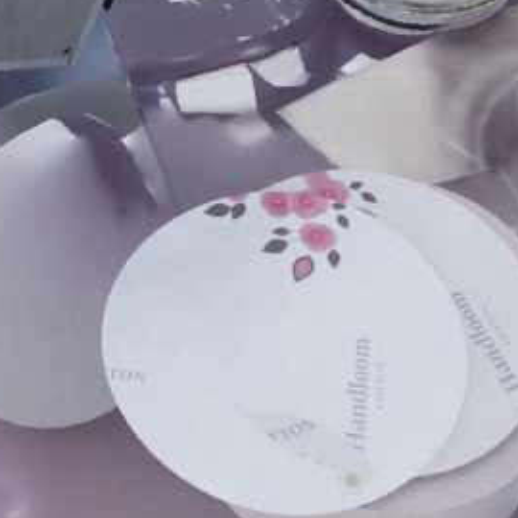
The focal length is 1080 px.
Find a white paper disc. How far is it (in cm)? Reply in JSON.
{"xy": [394, 378], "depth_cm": 56.8}
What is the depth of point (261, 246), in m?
0.62
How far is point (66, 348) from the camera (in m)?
1.05
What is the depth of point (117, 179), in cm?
89.1
